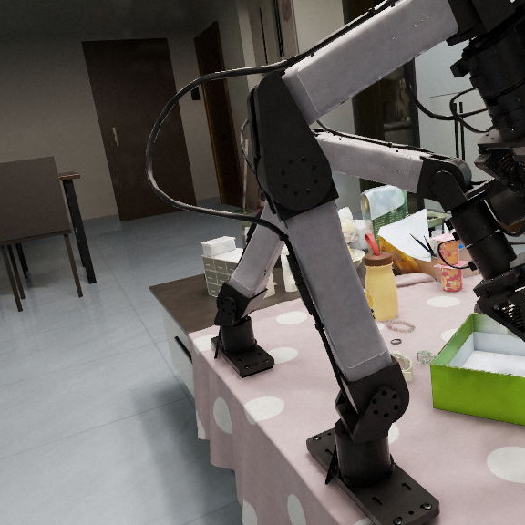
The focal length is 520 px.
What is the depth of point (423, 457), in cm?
66.1
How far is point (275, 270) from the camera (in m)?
1.65
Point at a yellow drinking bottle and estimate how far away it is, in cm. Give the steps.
Pixel: (379, 303)
Edge pixels: (379, 266), (384, 320)
Apparent size = √((384 - 379)² + (320 - 266)²) = 54 px
Real size ≈ 12.1 cm
Depth = focal length × real size / apparent size = 520 × 12.1 / 54 = 116.5 cm
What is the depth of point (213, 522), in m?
1.20
